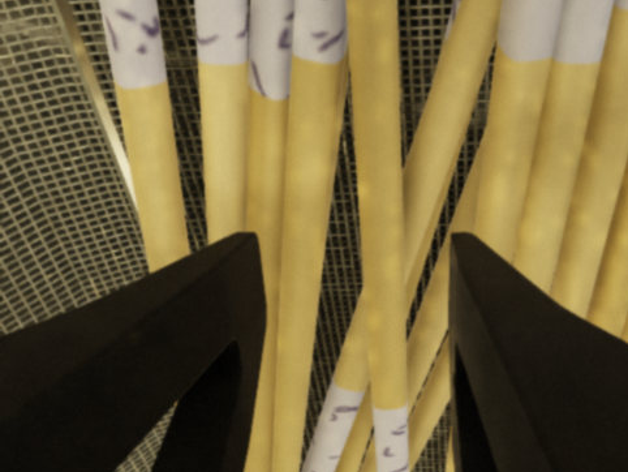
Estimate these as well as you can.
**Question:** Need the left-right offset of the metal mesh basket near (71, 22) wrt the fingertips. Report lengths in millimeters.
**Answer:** left 43 mm

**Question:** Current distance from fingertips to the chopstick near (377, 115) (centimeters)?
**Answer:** 2.1 cm

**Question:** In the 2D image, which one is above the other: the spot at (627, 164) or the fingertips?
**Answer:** the spot at (627, 164)

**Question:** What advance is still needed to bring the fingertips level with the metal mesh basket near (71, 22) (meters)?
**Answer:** 0.027 m

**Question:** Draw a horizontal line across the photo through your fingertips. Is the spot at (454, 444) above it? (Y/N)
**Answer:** N

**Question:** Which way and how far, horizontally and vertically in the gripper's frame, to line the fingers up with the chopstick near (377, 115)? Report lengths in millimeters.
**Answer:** right 3 mm / up 18 mm

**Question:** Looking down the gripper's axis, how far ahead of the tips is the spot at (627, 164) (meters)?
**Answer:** 0.017 m

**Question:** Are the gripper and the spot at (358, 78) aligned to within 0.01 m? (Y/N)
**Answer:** N

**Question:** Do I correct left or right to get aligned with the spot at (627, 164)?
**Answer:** right

